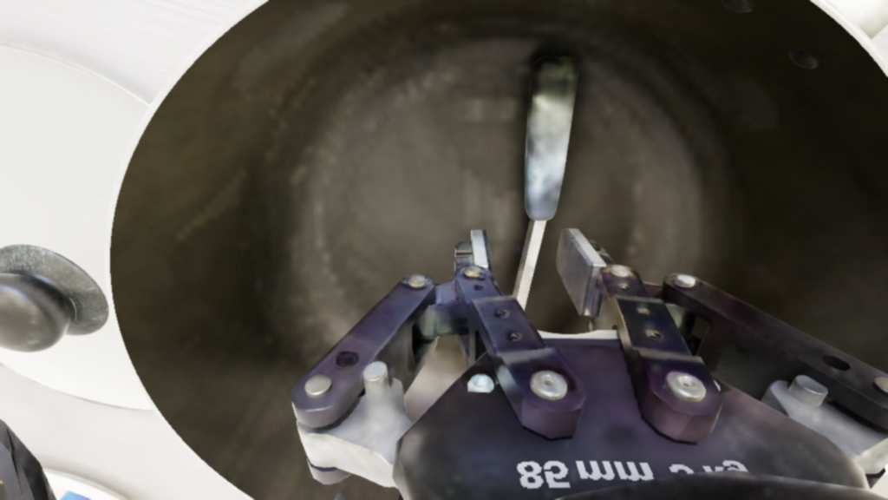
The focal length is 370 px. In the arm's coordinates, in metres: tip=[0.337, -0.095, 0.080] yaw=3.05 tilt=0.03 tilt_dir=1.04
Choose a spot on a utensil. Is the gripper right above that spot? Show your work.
Utensil: at (557, 72)
Spot straight below the gripper: (511, 214)
Gap right in the image ~ 0.012 m
Gap up in the image ~ 0.069 m
Image right, in the arm's axes = (cos(yaw), sin(yaw)) = (cos(3.05), sin(3.05)) = (-0.996, 0.091)
Image up, in the arm's axes = (-sin(yaw), cos(yaw)) = (-0.091, -0.996)
Move = gap right * image right + gap up * image up = 0.012 * (-0.996, 0.091) + 0.069 * (-0.091, -0.996) = (-0.018, -0.068) m
New position = tip + move = (0.337, -0.095) + (-0.018, -0.068) = (0.319, -0.163) m
Distance to move = sqrt((-0.018)**2 + (-0.068)**2) = 0.070 m
Lined up (within 0.02 m)? 0.070 >= 0.02, so no
